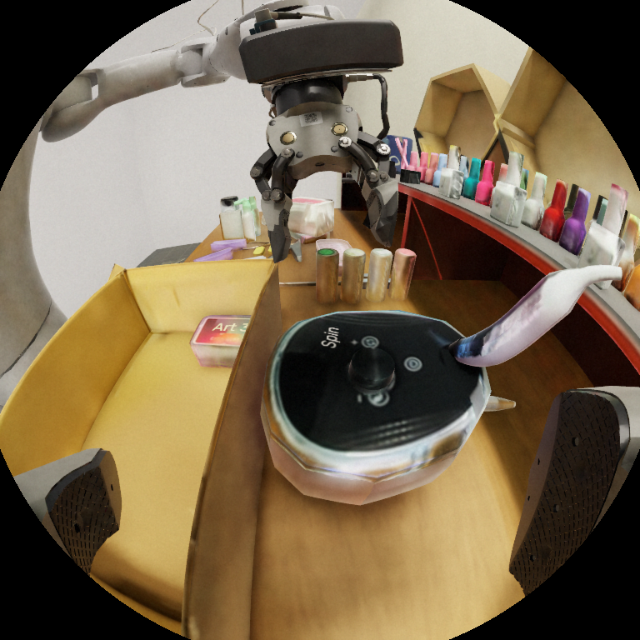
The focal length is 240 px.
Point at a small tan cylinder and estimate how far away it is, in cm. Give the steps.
Position in the image: (353, 286)
Edge pixels: (351, 303), (354, 248)
Span in pixels = sqrt((354 - 351)**2 + (303 - 248)**2) = 55 px
Actual span ~ 8.2 cm
Distance = focal length * actual span / span in pixels = 240 * 8.2 / 55 = 35.8 cm
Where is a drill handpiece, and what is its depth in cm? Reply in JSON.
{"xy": [518, 330], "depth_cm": 8.8}
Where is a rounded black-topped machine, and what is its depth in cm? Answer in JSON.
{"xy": [401, 408], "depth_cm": 11.8}
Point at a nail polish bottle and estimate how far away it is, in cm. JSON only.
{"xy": [552, 217], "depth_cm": 15.6}
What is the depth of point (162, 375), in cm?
23.9
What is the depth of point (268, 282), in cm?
20.2
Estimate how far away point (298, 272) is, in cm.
43.9
